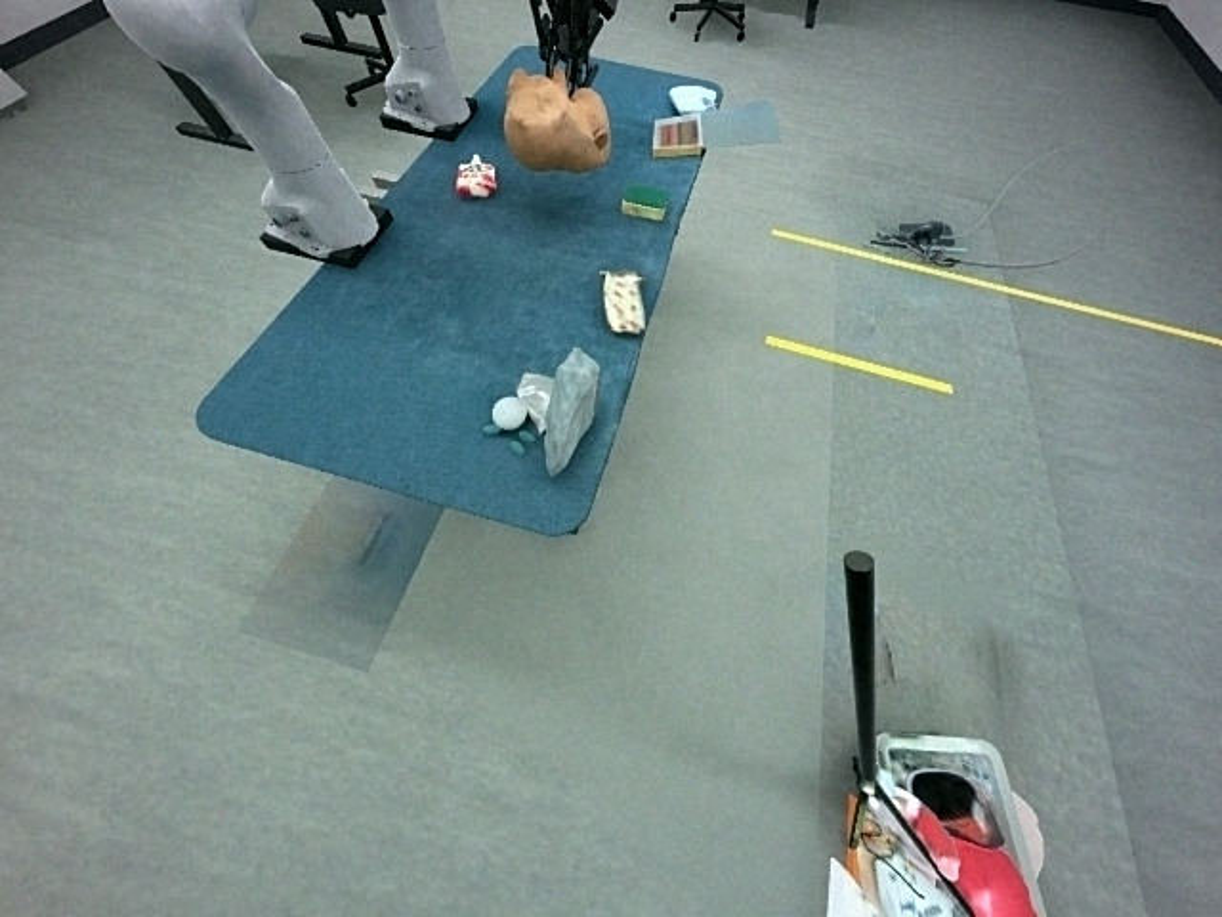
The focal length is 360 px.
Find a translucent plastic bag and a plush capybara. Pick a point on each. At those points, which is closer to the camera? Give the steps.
Translucent plastic bag: at (577, 390), depth ~ 52.8 cm
Plush capybara: at (581, 117), depth ~ 69.3 cm
Compare the depths: 52.8 < 69.3
Closer: translucent plastic bag
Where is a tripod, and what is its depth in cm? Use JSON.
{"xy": [862, 688], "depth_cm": 60.5}
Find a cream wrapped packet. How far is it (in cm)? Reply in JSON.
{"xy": [623, 293], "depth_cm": 76.1}
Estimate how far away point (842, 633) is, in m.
1.23
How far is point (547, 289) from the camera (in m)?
0.78
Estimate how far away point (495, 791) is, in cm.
102.5
